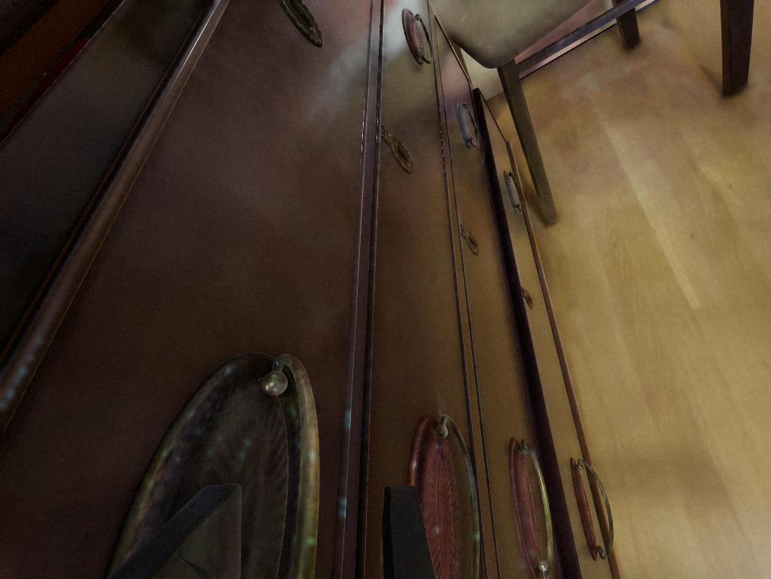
gripper nearer the drawer located at x=582, y=532 vs pixel x=174, y=152 = Pixel x=174, y=152
gripper nearer pixel x=123, y=293 vs pixel x=279, y=507 = Pixel x=279, y=507
